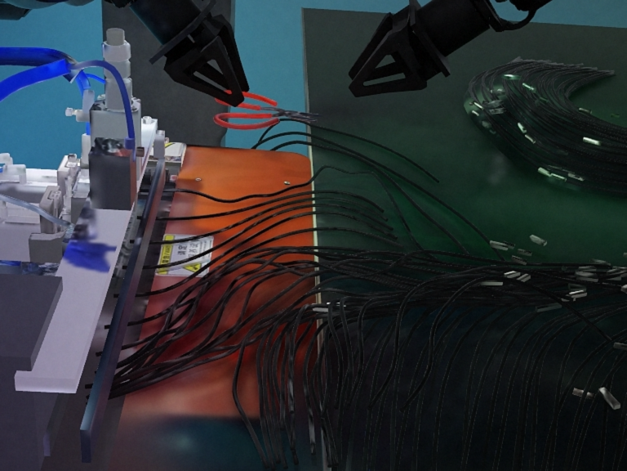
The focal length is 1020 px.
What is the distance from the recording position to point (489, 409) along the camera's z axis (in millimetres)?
801

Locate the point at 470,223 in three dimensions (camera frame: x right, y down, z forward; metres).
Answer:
(0.167, -0.013, 1.088)

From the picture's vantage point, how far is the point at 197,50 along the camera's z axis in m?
1.084

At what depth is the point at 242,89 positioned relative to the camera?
1162mm

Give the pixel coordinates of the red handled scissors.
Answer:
(286, 114)

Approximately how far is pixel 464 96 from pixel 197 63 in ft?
1.536

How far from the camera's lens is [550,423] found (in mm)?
788

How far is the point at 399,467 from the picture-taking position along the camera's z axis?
740 mm

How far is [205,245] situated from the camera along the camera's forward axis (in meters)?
1.012

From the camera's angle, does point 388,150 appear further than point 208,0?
No

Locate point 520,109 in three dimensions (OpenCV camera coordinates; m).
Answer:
(0.270, -0.164, 1.333)

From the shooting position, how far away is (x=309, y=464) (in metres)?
0.744

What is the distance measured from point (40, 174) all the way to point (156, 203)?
13.0cm

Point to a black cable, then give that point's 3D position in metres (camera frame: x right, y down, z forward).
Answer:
[415, 205], at (0.112, -0.032, 1.115)

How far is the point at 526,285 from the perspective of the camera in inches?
35.62

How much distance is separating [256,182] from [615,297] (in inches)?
16.17

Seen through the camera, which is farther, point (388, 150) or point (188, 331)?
point (388, 150)

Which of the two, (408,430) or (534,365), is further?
(534,365)

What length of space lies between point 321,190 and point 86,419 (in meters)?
0.489

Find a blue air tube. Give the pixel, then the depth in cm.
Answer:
(127, 109), 87.0 cm
